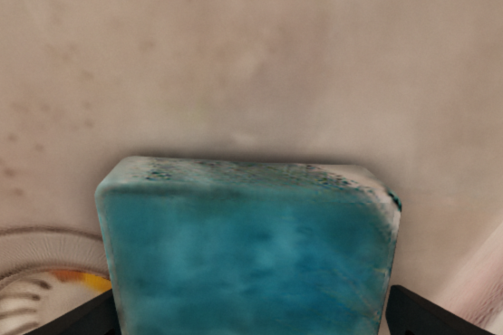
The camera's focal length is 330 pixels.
Fingertips to point (x=126, y=101), what's the distance?
=> 8 centimetres
